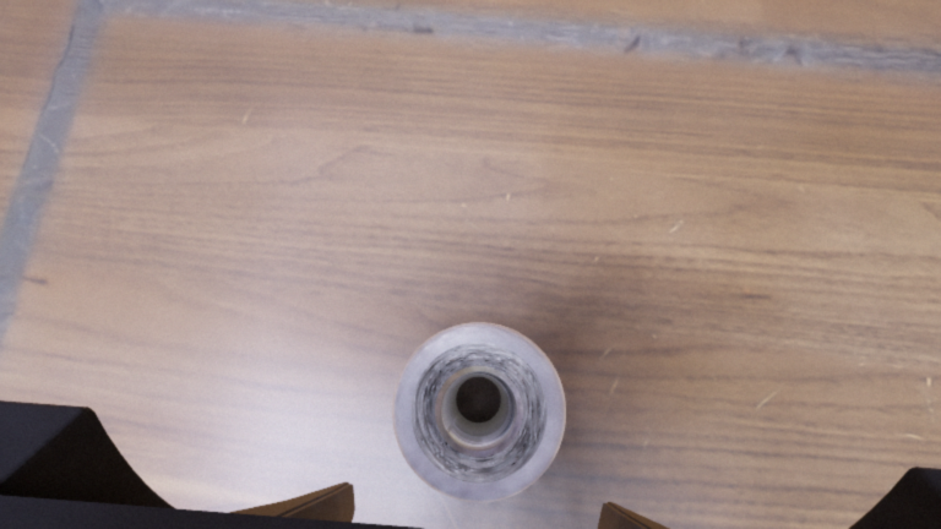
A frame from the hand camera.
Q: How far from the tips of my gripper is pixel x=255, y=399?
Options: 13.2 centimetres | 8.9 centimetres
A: 13.2 centimetres
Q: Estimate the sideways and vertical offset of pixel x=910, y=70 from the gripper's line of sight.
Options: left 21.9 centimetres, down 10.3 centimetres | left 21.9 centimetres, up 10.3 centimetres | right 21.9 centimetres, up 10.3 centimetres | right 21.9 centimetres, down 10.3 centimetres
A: right 21.9 centimetres, up 10.3 centimetres
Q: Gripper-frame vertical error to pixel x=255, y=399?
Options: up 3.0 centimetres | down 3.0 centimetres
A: down 3.0 centimetres
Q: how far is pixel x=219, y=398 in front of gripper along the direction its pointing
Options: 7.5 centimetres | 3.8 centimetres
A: 7.5 centimetres
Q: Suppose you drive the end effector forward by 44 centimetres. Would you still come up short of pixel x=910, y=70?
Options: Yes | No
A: No
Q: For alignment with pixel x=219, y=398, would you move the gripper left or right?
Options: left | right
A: left
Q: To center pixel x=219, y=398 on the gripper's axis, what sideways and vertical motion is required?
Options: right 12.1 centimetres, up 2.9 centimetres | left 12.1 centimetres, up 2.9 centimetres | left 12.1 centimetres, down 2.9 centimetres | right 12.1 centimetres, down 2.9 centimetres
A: left 12.1 centimetres, down 2.9 centimetres
